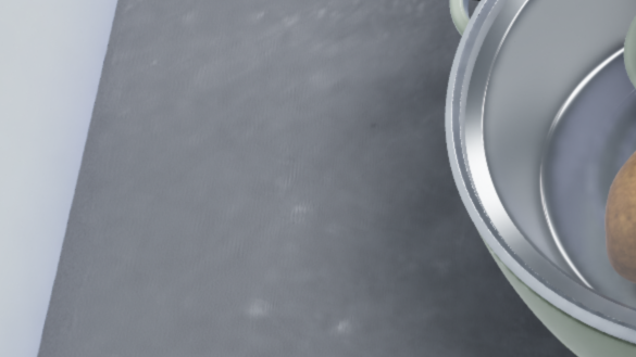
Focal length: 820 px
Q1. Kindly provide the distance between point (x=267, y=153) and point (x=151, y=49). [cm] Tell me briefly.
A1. Close to 18.6 cm.

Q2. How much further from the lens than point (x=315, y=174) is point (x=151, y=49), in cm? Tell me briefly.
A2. Roughly 13.5 cm farther from the camera.

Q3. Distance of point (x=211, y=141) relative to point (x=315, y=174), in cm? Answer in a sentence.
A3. It comes to 10.8 cm.

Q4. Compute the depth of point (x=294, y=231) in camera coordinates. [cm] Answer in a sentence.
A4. That's 61.1 cm.

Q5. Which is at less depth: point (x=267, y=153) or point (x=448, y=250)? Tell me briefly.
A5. point (x=448, y=250)

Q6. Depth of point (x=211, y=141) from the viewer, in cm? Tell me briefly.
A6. 68.3 cm, roughly.

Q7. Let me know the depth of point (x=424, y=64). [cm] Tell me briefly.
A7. 62.6 cm, roughly.

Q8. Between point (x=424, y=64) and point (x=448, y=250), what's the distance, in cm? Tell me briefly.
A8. Around 15.4 cm, point to point.

